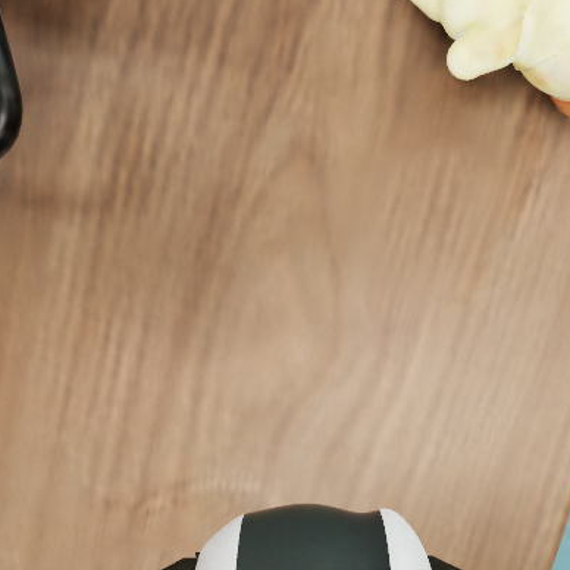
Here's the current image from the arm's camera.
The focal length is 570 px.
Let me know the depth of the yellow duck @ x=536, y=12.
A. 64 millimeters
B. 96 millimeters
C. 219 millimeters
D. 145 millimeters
D
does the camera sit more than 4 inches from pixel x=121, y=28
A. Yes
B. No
A
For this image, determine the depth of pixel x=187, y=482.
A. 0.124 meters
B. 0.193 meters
B
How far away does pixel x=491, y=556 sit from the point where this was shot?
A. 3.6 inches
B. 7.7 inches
B
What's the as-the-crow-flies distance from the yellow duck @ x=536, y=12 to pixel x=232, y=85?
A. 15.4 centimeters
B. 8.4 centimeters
B
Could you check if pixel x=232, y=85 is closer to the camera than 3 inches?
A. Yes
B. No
B
